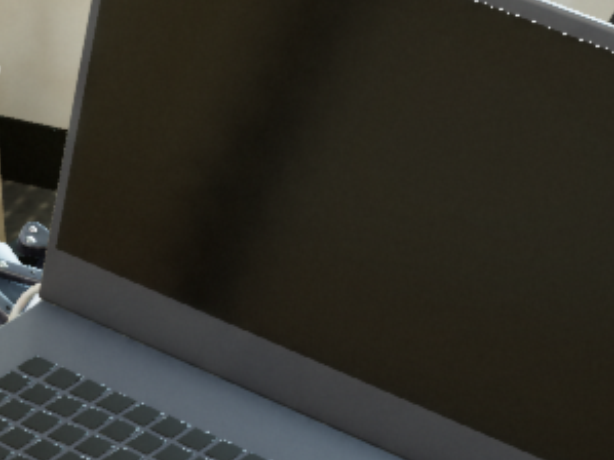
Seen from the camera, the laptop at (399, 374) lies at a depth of 8.8 feet.
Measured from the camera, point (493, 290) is 8.6 feet away.
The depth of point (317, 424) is 8.9 feet.
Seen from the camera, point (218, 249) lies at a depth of 9.0 feet.
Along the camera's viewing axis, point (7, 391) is 9.0 feet out.
